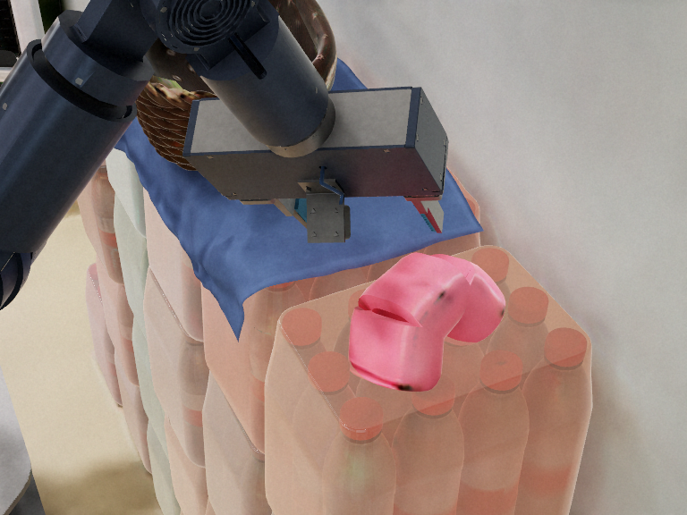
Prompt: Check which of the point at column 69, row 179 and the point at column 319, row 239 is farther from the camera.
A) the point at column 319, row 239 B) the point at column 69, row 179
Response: A

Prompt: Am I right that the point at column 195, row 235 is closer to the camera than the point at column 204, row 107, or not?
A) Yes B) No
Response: B

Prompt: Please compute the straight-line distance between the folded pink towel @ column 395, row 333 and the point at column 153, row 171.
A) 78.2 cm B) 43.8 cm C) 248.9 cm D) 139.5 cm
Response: B

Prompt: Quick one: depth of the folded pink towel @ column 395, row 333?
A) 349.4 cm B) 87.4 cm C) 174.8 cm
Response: B

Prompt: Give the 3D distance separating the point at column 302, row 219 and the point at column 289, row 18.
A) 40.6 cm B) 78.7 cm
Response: A

